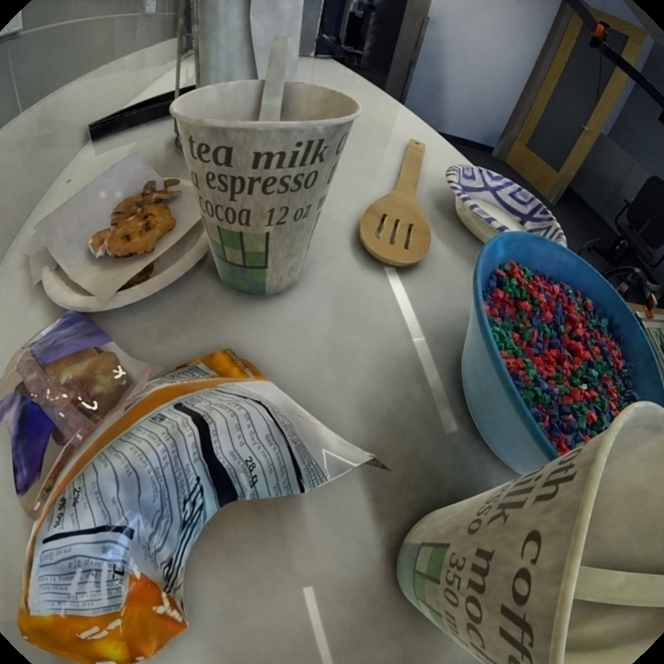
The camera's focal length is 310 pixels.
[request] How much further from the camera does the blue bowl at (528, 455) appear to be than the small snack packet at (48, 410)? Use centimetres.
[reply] 2.9cm
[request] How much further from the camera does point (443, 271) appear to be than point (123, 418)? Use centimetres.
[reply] 15.0cm
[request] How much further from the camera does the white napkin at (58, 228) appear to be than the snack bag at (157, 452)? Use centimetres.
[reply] 8.5cm
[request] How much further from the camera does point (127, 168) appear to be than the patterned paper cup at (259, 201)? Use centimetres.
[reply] 7.7cm
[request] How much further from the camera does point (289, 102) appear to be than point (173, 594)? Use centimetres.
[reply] 7.4cm
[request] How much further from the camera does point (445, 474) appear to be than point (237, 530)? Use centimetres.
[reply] 3.0cm
